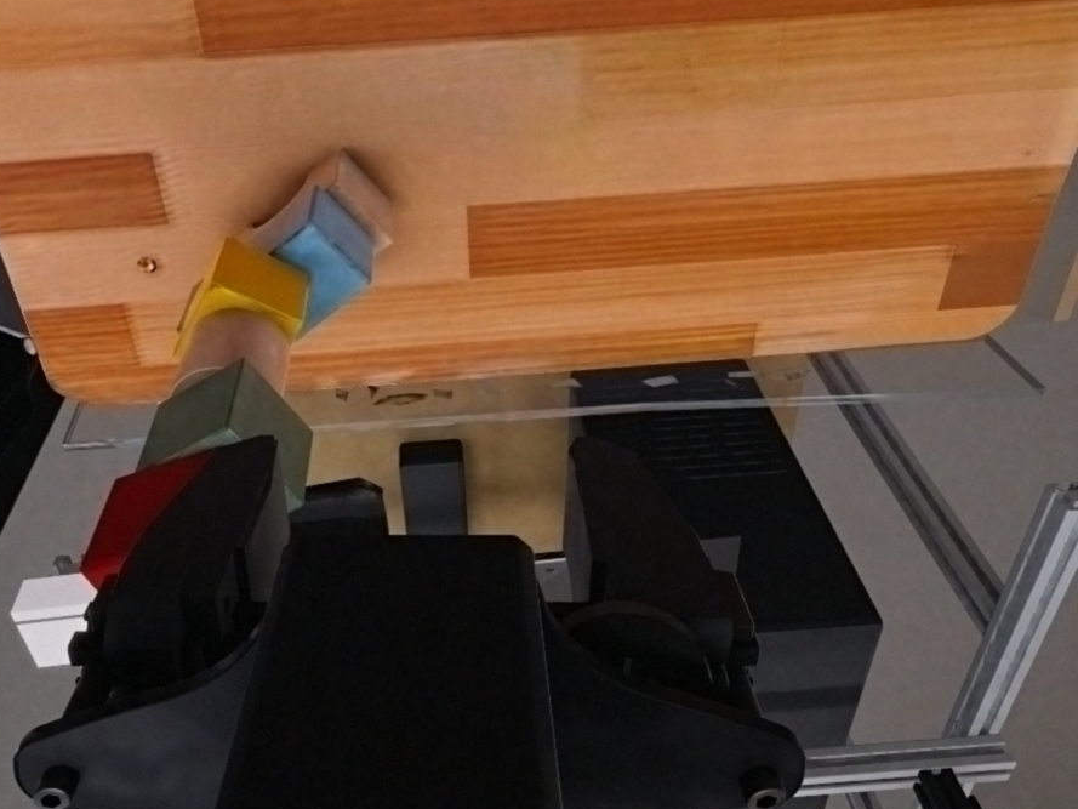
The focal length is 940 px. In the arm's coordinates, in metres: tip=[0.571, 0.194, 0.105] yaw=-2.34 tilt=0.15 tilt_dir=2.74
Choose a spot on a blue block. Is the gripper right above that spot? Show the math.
Blue block: at (344, 258)
Spot straight below the gripper: (412, 129)
Error right in the image ≈ -0.022 m
Error up in the image ≈ -0.019 m
Image right, in the arm's axes = (cos(yaw), sin(yaw)) = (cos(-2.34), sin(-2.34)) = (-0.696, -0.718)
Image up, in the arm's axes = (-sin(yaw), cos(yaw)) = (0.718, -0.696)
Move = error right × image right + error up × image up = -0.022 × (-0.696, -0.718) + (-0.019) × (0.718, -0.696) = (0.002, 0.029) m
Goal = tip + move = (0.571, 0.194) + (0.002, 0.029) = (0.573, 0.223) m
Distance to move = √(0.002² + 0.029²) = 0.029 m
Lined up (within 0.02 m)? 0.029 ≥ 0.02, so no
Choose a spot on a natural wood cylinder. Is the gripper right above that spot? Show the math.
Natural wood cylinder: at (267, 353)
Spot straight below the gripper: (412, 129)
Error right in the image ≈ -0.041 m
Error up in the image ≈ -0.021 m
Image right, in the arm's axes = (cos(yaw), sin(yaw)) = (cos(-2.34), sin(-2.34)) = (-0.696, -0.718)
Image up, in the arm's axes = (-sin(yaw), cos(yaw)) = (0.718, -0.696)
Move = error right × image right + error up × image up = -0.041 × (-0.696, -0.718) + (-0.021) × (0.718, -0.696) = (0.013, 0.044) m
Goal = tip + move = (0.571, 0.194) + (0.013, 0.044) = (0.584, 0.238) m
Distance to move = √(0.013² + 0.044²) = 0.046 m
Lined up (within 0.02 m)? 0.046 ≥ 0.02, so no
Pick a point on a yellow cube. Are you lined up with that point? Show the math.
Yellow cube: at (224, 280)
Spot straight below the gripper: (412, 129)
Error right in the image ≈ -0.054 m
Error up in the image ≈ -0.010 m
Image right, in the arm's axes = (cos(yaw), sin(yaw)) = (cos(-2.34), sin(-2.34)) = (-0.696, -0.718)
Image up, in the arm's axes = (-sin(yaw), cos(yaw)) = (0.718, -0.696)
Move = error right × image right + error up × image up = -0.054 × (-0.696, -0.718) + (-0.010) × (0.718, -0.696) = (0.030, 0.046) m
Goal = tip + move = (0.571, 0.194) + (0.030, 0.046) = (0.601, 0.240) m
Distance to move = √(0.030² + 0.046²) = 0.055 m
Lined up (within 0.02 m)? 0.055 ≥ 0.02, so no
